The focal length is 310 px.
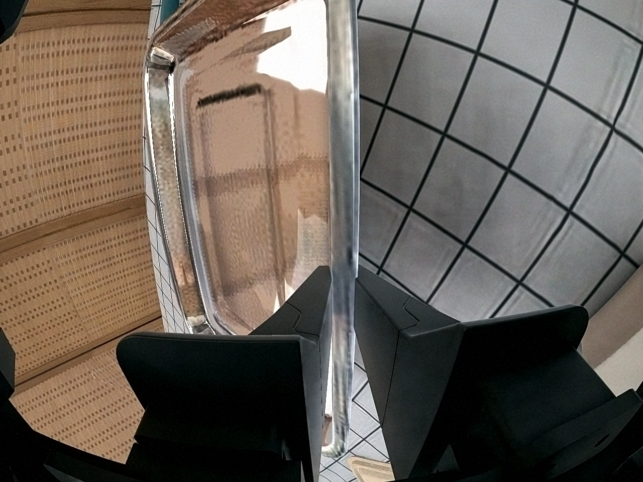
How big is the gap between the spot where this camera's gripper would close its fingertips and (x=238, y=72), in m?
0.10

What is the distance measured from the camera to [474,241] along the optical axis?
153 millimetres

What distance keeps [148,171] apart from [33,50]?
1.285ft

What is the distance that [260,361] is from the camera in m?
0.04

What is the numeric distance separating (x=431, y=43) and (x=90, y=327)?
1.10 metres

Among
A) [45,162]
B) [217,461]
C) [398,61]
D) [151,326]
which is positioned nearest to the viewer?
[217,461]

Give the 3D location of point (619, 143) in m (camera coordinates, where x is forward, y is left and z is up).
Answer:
(0.088, -0.136, 0.045)

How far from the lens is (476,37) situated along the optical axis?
11.5 centimetres

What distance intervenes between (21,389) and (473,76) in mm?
1277

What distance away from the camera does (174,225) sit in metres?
0.21

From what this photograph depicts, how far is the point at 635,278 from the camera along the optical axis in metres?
0.09

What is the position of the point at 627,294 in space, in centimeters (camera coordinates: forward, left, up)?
(9.4, -14.6, -2.6)

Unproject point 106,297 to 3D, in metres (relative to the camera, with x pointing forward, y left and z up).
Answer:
(0.780, 0.665, -0.175)

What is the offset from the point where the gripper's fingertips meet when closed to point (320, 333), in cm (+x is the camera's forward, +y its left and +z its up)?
(-5.1, 0.6, -0.5)

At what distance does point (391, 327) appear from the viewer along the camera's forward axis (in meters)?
0.07

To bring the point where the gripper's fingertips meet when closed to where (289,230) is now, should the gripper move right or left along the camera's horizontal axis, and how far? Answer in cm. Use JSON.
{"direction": "left", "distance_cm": 1.9}

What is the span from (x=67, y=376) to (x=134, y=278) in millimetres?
438

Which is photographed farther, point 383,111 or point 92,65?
point 92,65

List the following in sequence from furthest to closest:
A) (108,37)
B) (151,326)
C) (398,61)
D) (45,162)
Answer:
1. (151,326)
2. (45,162)
3. (108,37)
4. (398,61)

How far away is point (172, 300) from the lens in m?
0.50

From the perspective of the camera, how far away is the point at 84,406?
0.69m

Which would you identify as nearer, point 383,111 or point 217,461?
point 217,461

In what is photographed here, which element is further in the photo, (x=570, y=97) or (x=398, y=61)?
(x=398, y=61)

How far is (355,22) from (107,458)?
1173 millimetres

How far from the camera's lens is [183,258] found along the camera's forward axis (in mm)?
224

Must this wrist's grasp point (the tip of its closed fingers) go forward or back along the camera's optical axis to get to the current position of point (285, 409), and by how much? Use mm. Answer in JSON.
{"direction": "back", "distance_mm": 71}

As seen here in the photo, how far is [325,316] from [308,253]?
58 millimetres
